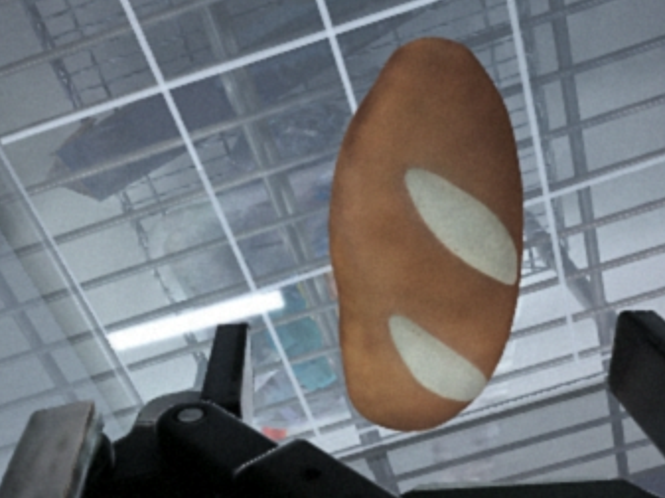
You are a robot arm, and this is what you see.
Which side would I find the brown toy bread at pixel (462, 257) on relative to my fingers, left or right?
right
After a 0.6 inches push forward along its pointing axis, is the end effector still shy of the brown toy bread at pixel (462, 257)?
yes
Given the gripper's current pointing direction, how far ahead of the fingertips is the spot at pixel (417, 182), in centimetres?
4.3
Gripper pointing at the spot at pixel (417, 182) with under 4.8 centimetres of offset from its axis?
yes
